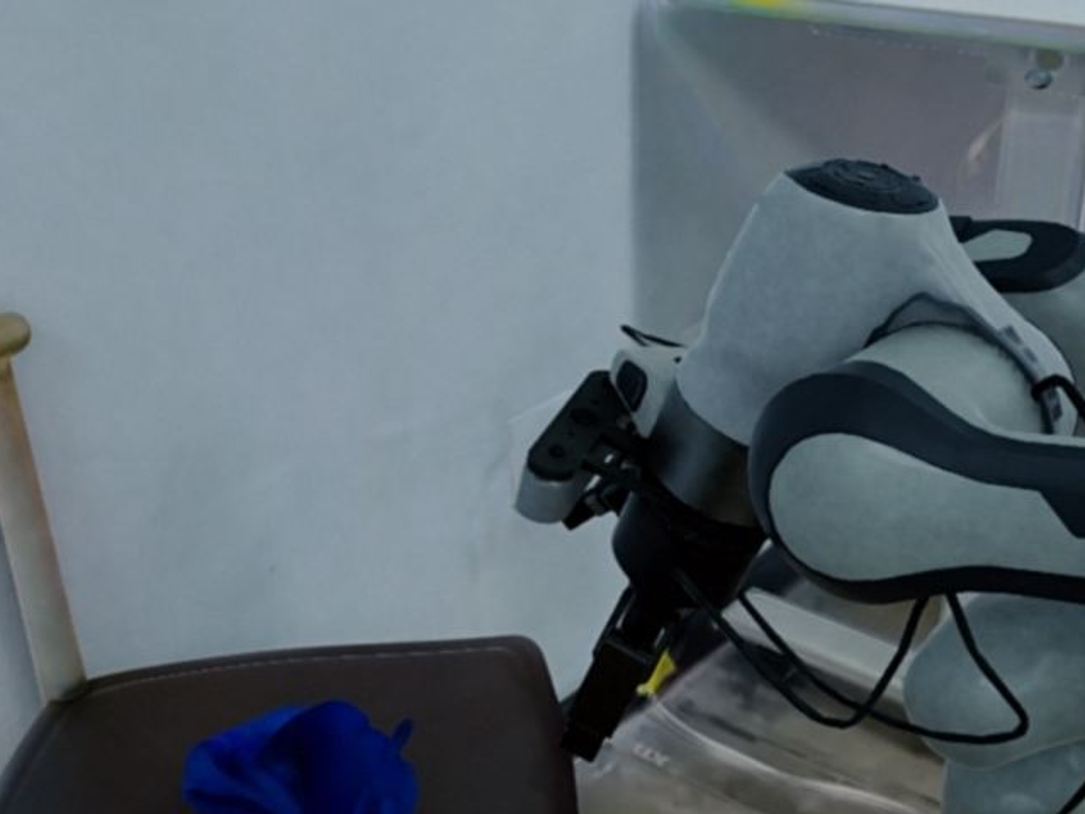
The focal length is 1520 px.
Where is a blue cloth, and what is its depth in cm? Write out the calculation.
Location: (277, 785)
Edges: (182, 794), (415, 780)
Span in the image = √((415 - 182)² + (794 - 780)²) = 233 px
True span ≈ 12.7 cm
Distance from the camera = focal length · true span / span in the image = 1520 · 12.7 / 233 = 82.8 cm
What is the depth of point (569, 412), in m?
0.81
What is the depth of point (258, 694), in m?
1.00
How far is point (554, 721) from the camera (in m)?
0.97
